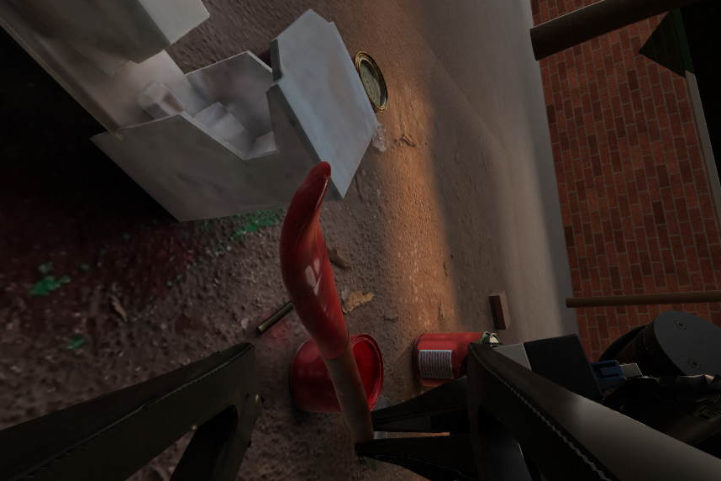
How does the arm need to move the fingertips, in the gripper frame, to reach the white toy model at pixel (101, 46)? A rough figure will do. Spell it out.
=> seventeen centimetres to the left; ten centimetres up; seventeen centimetres forward
distance left right from fingers to the spot at pixel (97, 2)? A rough figure will do. Spell it out.
=> fifteen centimetres to the left
Say whether the paint brush is left of the gripper. Write 1 for yes and 0 for no.
=> 1
left or right to line up w/ the spot at pixel (435, 393)?
=> right
how far is the spot at pixel (97, 2) off the gripper line vertically in the hand cam
A rough figure will do. Spell it out.
=> twelve centimetres up
What offset, measured in the gripper's frame, separates the fingertips from the spot at pixel (658, 375)? A rough figure will do. Spell it out.
=> fifteen centimetres to the right; seven centimetres down; nine centimetres forward
The spot at pixel (97, 2): how far in front of the fingers, along the direction the hand points? A rough figure will do. Spell it out.
=> fifteen centimetres
To line the tool tip up with the paint brush, do you move up or down in the image?
=> up
